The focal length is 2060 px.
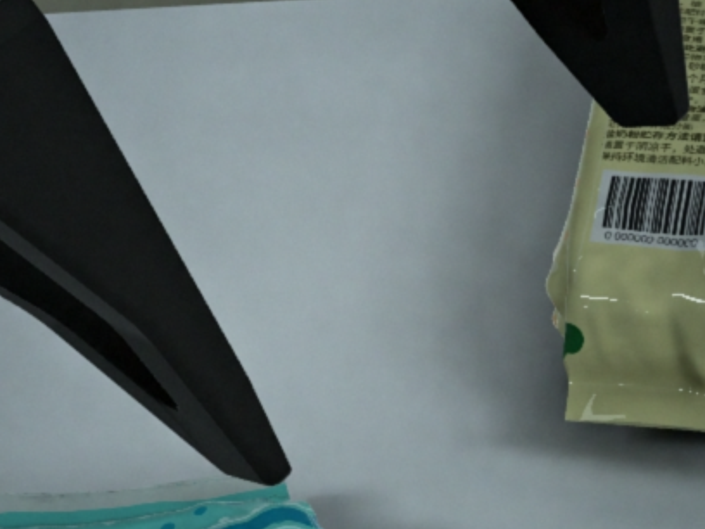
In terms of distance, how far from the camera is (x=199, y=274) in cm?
53.1

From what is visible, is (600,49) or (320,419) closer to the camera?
(600,49)

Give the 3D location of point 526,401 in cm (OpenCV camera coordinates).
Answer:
(4.2, 3.3, 50.1)

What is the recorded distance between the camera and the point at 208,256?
0.534 m

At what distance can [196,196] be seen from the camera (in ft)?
1.792

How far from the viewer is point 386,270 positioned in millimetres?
527

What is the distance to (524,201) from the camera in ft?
1.763

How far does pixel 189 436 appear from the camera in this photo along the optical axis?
26.4 cm

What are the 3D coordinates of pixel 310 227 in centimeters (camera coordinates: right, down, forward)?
(-1.1, -1.0, 53.7)

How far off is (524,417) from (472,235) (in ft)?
0.186

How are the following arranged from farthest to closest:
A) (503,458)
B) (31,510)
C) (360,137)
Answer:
(360,137), (503,458), (31,510)

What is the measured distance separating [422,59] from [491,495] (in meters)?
0.140

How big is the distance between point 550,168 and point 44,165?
0.337 meters

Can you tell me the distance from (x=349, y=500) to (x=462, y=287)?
2.64 inches

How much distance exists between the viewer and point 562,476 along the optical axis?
0.488 meters

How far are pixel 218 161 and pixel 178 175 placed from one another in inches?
0.45

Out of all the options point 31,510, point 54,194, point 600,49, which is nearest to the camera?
point 54,194

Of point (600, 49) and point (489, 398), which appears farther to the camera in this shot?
point (489, 398)

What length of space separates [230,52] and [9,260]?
0.323 meters

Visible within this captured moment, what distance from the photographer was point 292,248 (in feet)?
1.751

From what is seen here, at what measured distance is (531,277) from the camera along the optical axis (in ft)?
1.715

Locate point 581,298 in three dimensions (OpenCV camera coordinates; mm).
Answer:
(51, 8, 463)
